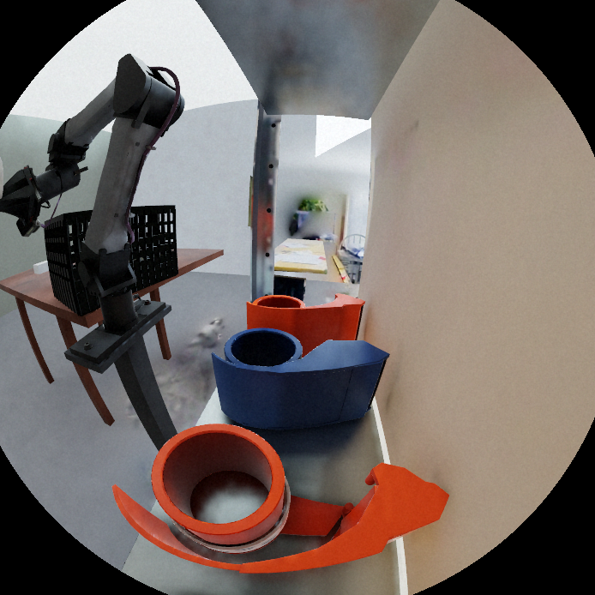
### Estimate how far from the lens the orange tape dispenser at pixel <397, 514> is. Reply in plain English.
Somewhere near 60 mm.

### So how far away from us is the surface at <342, 295> in this picture? Reply in plain English.
I'd estimate 317 mm.

### Which is farther away in this picture, the surface at <58, 294> or the surface at <374, 87>? Reply in plain English.
The surface at <58, 294> is further away.

### Could you estimate how far the blue tape dispenser at pixel <340, 391> is from the camera? Reply in plain English.
181 mm from the camera.

### Is it the case that the surface at <265, 399> lies farther from the camera than the surface at <63, 267>? Reply YES or NO.
NO

### Please estimate how far the surface at <355, 447> lies from the surface at <374, 87>. Reply in plain English.
I get 392 mm.

